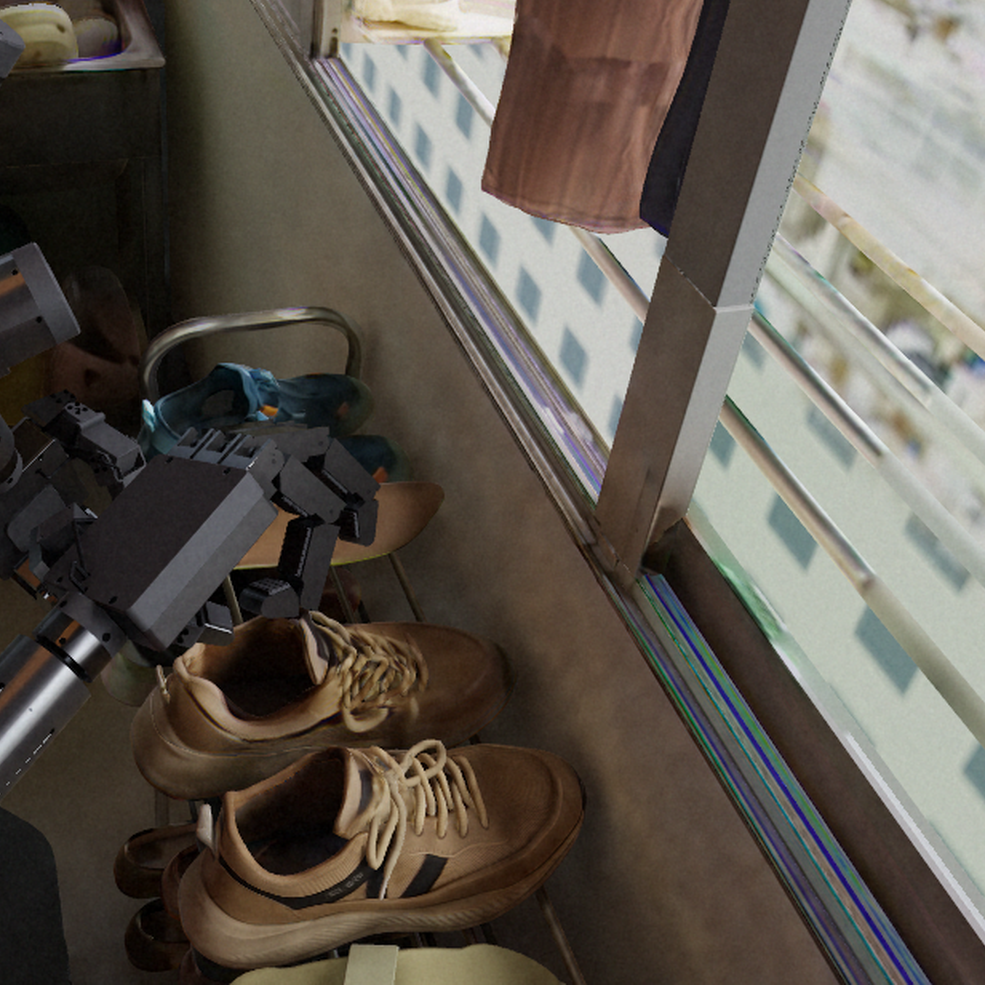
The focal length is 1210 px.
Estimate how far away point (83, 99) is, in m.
1.905
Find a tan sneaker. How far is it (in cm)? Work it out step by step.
Position in the image: (458, 840)
Opposite edges: (180, 880), (586, 799)
Size in pixels = √((586 - 180)² + (880 - 799)²) = 414 px
True size ≈ 28.6 cm
Depth = focal length × true size / size in pixels = 1210 × 28.6 / 414 = 83.6 cm
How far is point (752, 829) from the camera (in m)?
0.689
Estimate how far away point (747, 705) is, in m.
0.749
